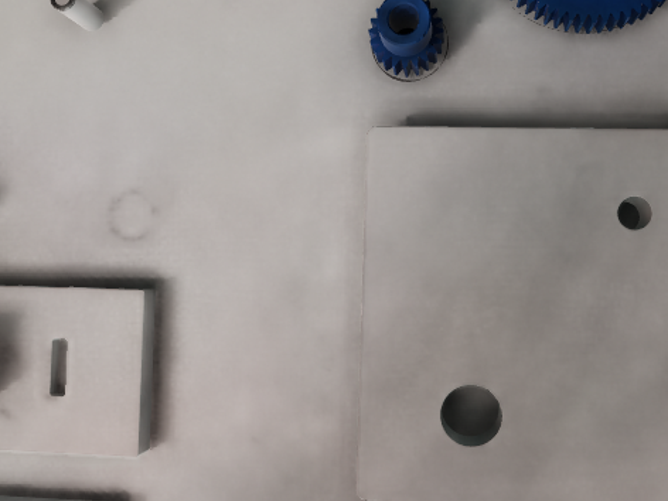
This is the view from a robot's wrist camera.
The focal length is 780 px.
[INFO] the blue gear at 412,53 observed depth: 22 centimetres
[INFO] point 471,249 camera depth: 22 centimetres
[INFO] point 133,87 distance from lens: 25 centimetres
